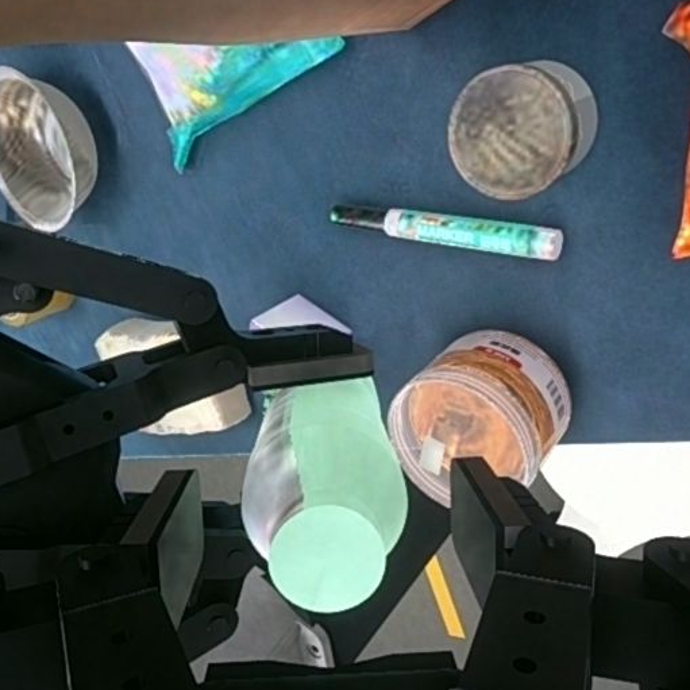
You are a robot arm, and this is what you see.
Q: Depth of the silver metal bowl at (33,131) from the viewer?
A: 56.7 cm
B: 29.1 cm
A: A: 56.7 cm
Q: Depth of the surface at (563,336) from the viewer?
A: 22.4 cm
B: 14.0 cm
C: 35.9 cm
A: C: 35.9 cm
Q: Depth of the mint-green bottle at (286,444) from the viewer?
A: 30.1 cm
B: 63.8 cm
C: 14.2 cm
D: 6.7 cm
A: C: 14.2 cm
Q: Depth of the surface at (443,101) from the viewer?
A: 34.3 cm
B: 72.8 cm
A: A: 34.3 cm
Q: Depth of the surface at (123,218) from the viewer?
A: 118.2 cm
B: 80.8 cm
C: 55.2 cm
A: C: 55.2 cm
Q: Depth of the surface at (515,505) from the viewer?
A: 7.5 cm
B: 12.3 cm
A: B: 12.3 cm
